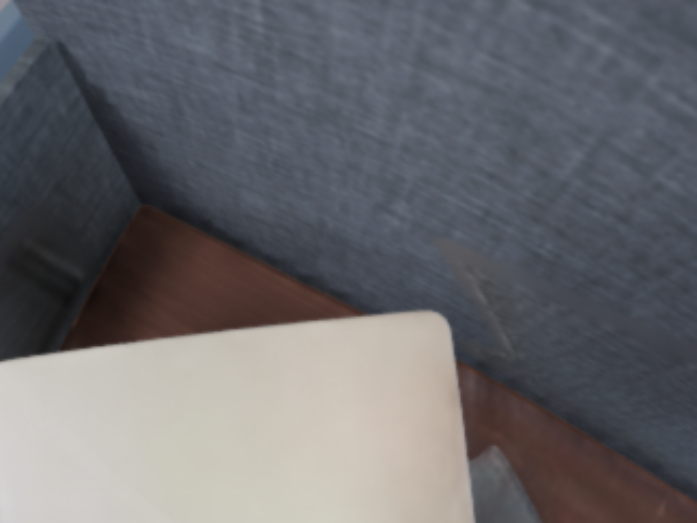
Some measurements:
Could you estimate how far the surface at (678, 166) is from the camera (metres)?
Roughly 0.114 m
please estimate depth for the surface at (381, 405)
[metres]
Roughly 0.174 m
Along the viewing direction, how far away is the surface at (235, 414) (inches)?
Roughly 6.7 in
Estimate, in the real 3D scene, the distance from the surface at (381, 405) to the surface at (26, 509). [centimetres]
Roughly 11.3 cm
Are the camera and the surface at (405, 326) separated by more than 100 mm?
Yes
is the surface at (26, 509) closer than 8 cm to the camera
No
